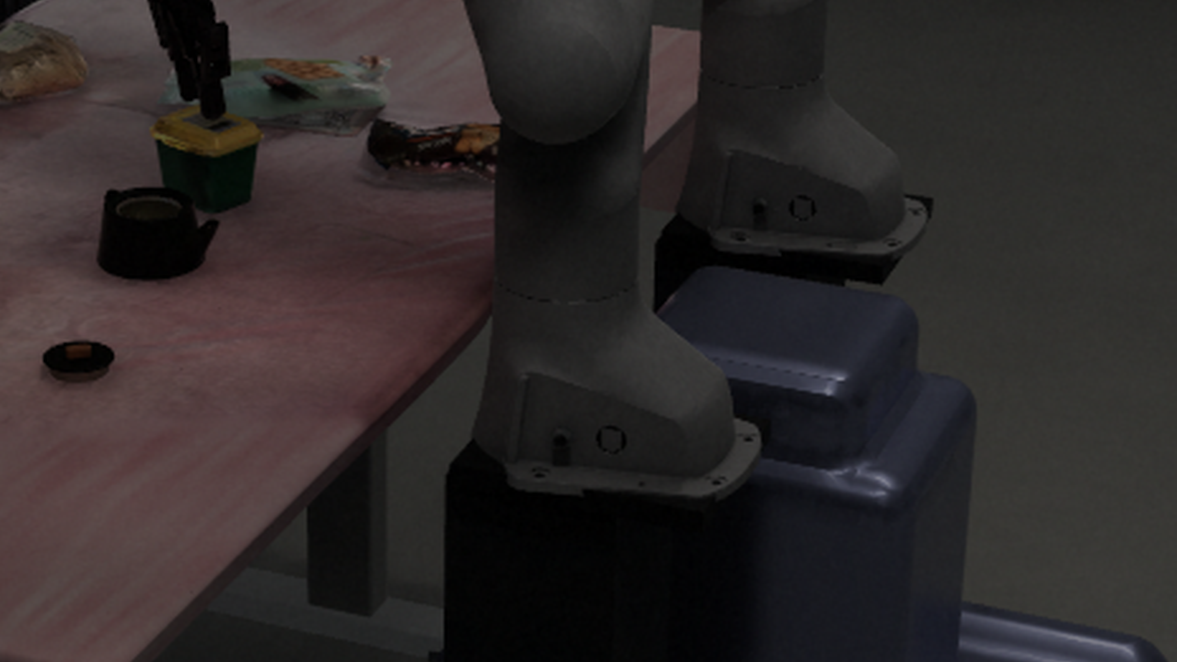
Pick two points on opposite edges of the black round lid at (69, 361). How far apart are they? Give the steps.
Real size ≈ 5.8 cm
Edges: (43, 361), (113, 361)
Apparent size = 113 - 43 = 70 px
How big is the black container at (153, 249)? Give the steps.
Real size ≈ 10.3 cm
Edges: (98, 234), (214, 234)
Apparent size = 214 - 98 = 116 px
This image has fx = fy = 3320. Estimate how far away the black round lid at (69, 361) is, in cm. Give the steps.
Distance = focal length · real size / apparent size = 3320 · 5.8 / 70 = 275.1 cm
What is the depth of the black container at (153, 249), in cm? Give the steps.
Distance = focal length · real size / apparent size = 3320 · 10.3 / 116 = 294.8 cm
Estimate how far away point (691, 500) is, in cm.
247.8
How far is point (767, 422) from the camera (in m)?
2.599
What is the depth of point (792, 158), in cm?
290.5
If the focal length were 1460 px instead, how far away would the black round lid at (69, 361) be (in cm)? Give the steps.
Distance = focal length · real size / apparent size = 1460 · 5.8 / 70 = 121.0 cm
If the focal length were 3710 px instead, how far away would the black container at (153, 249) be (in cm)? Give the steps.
Distance = focal length · real size / apparent size = 3710 · 10.3 / 116 = 329.4 cm
